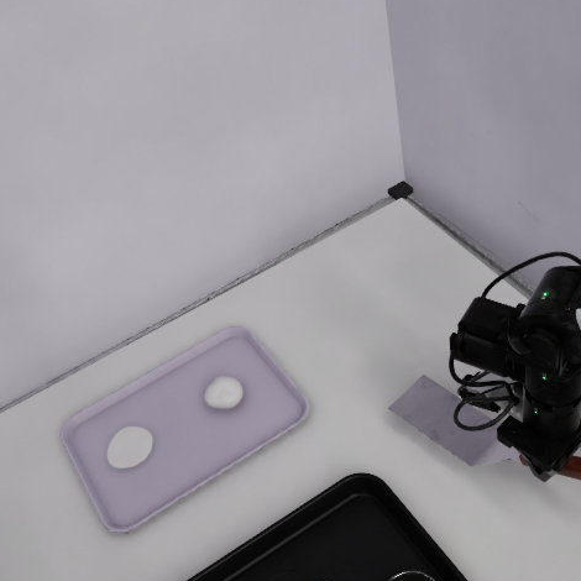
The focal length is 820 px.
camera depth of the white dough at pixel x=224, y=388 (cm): 116.1
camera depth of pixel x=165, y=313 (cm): 134.2
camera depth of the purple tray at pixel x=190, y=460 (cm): 111.5
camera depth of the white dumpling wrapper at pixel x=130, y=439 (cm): 115.4
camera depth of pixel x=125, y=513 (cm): 107.6
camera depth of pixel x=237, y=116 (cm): 120.2
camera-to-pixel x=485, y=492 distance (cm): 100.6
